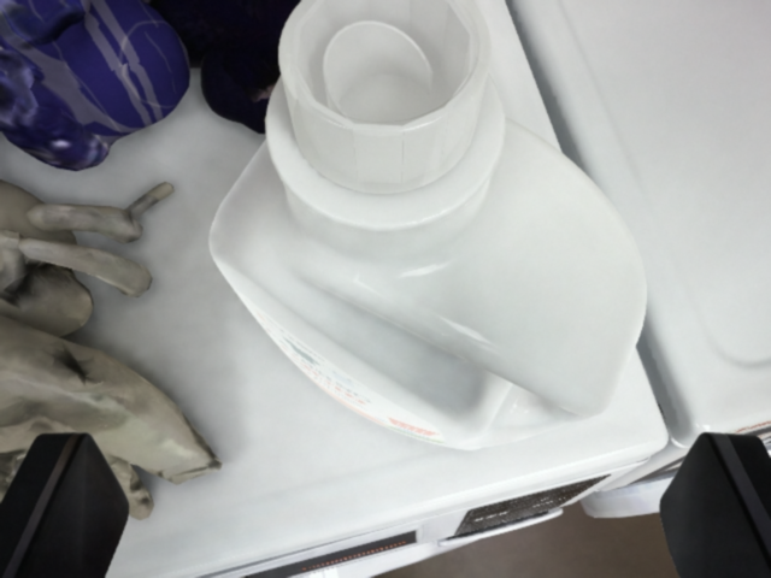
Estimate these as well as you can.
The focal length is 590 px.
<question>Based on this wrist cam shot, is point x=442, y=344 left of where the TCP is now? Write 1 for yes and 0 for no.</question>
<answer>0</answer>
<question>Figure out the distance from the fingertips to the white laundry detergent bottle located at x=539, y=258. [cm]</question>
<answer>9.0 centimeters</answer>
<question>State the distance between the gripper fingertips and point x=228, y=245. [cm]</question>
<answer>11.4 centimeters</answer>
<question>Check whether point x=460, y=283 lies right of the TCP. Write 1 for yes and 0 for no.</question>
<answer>1</answer>
